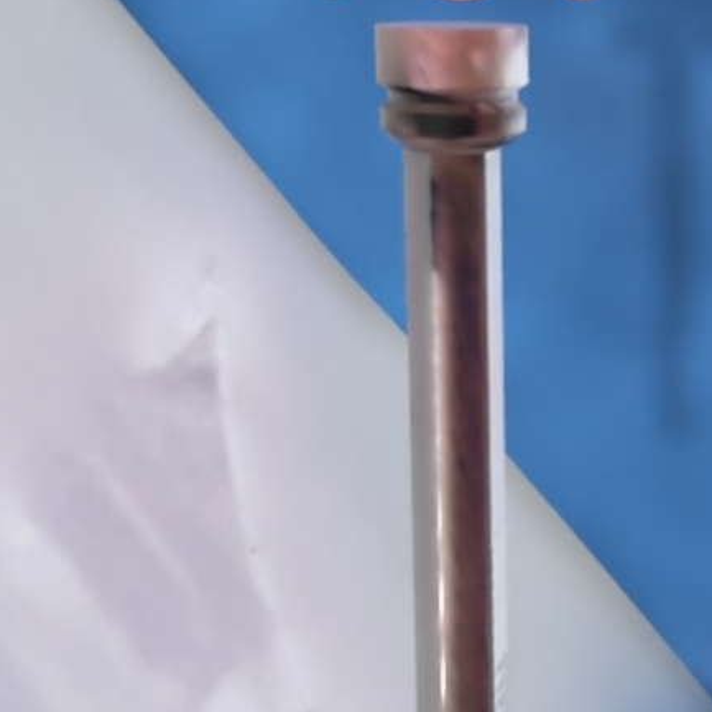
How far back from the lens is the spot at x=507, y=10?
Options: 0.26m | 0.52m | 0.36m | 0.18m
0.26m
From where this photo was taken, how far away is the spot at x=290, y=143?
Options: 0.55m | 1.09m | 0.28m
0.28m
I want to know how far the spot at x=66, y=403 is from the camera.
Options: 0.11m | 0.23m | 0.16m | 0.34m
0.23m
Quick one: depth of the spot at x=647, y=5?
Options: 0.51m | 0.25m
0.25m
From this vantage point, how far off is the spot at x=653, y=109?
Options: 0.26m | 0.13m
0.26m
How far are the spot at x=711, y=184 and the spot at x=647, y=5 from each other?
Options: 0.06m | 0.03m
0.03m
